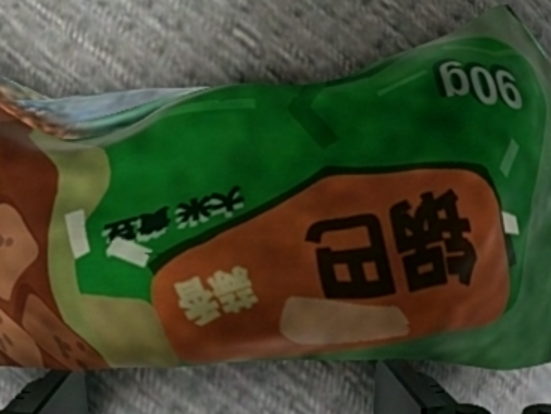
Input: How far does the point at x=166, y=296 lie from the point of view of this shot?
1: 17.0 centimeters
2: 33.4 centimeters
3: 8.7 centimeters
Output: 3
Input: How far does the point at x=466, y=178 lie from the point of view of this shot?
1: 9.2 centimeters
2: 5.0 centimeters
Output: 1
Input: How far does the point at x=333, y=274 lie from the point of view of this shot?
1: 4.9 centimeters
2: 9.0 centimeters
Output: 2
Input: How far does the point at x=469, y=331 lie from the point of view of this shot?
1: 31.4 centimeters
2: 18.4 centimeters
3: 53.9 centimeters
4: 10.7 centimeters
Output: 4
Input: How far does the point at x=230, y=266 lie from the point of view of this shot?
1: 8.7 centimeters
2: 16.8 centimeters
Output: 1
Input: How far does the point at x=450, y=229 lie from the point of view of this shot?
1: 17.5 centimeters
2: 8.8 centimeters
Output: 2
